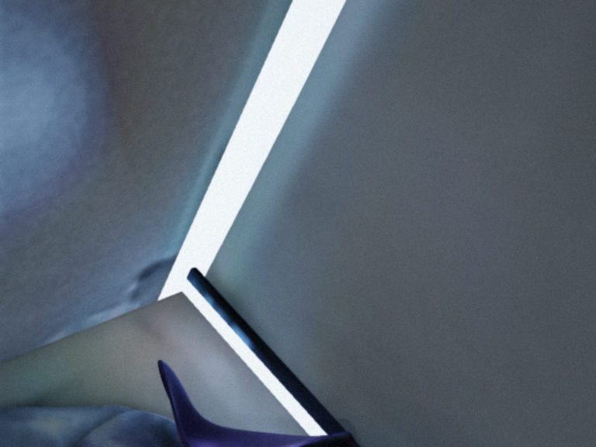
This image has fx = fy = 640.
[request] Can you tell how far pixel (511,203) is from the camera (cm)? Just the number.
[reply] 42.7
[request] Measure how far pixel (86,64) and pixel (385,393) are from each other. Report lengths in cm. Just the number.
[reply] 34.2
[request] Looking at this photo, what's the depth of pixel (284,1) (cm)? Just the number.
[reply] 45.2
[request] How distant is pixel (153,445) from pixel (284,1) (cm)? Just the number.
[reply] 32.8
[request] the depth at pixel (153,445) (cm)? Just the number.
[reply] 45.2
